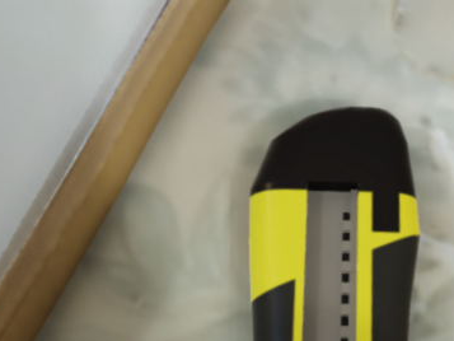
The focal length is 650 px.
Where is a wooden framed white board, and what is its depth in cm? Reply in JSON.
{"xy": [112, 115], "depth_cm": 14.9}
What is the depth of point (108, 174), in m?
0.150
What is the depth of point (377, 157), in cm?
14.4
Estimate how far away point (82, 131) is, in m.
0.151
